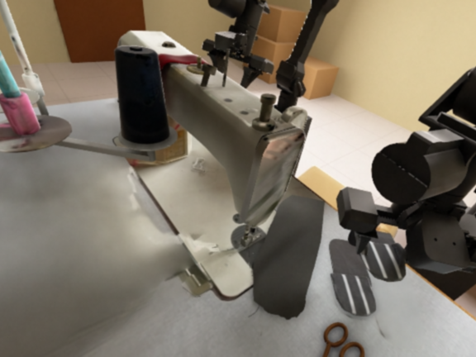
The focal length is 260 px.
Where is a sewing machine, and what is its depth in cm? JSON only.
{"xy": [270, 140], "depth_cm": 29.0}
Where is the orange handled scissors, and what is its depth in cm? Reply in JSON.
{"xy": [330, 343], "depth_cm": 34.5}
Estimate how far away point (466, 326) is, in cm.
40.0
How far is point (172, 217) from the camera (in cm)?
47.5
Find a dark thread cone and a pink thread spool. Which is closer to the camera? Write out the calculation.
Dark thread cone: at (143, 72), depth ≈ 33.6 cm
Pink thread spool: at (24, 123), depth ≈ 40.7 cm
Compare the depths: 33.6 < 40.7
Answer: dark thread cone
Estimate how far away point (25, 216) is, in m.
0.430
